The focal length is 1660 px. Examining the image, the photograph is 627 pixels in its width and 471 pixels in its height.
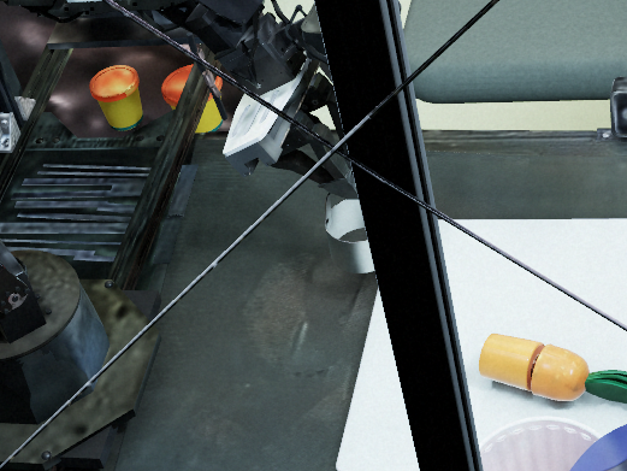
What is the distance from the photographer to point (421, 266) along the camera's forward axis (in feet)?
1.845

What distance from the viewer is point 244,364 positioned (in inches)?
53.72

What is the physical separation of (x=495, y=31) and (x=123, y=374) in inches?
29.70

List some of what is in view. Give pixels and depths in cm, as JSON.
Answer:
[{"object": "orange toy carrot", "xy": [571, 371], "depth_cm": 124.0}]

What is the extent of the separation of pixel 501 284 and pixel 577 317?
0.073m

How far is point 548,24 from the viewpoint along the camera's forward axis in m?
1.899

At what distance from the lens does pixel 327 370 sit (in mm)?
1343

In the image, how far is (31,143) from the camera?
5.367ft

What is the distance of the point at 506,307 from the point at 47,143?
524 mm

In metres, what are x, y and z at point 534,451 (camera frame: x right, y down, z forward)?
(0.150, 0.147, 1.139)

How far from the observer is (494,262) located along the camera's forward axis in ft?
4.560

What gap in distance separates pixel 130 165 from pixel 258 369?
316 millimetres

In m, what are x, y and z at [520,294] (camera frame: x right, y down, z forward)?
(0.167, 0.048, 1.358)

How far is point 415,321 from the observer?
590 millimetres

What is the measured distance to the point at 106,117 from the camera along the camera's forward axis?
1.905 m
